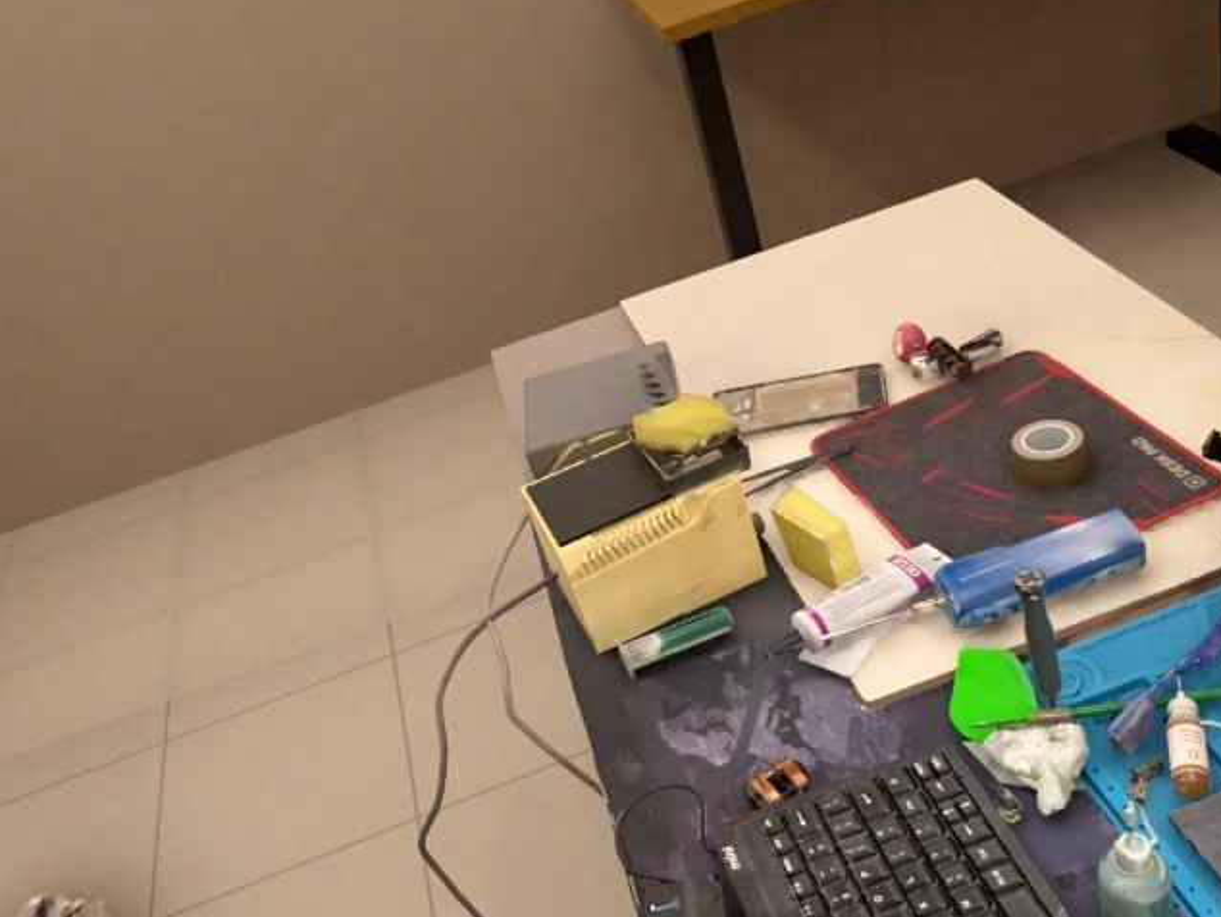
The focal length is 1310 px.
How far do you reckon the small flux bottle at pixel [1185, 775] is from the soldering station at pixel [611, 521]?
~39.2 cm
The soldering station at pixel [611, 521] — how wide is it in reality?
~14.2 cm
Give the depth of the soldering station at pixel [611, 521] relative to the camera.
~88.5 cm
